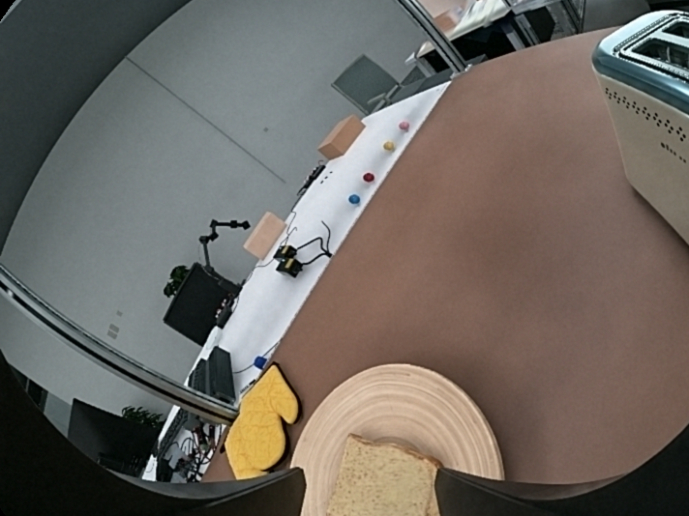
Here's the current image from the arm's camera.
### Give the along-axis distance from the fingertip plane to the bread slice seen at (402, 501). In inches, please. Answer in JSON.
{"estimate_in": 4.3}

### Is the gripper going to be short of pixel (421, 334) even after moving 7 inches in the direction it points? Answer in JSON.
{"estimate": true}

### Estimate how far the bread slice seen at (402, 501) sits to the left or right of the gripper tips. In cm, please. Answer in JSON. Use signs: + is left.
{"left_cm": -3.0}

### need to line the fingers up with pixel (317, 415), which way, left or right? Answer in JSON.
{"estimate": "left"}

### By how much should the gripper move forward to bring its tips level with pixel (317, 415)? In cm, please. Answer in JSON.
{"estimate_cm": 25.9}

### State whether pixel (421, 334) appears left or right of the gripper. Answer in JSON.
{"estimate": "right"}

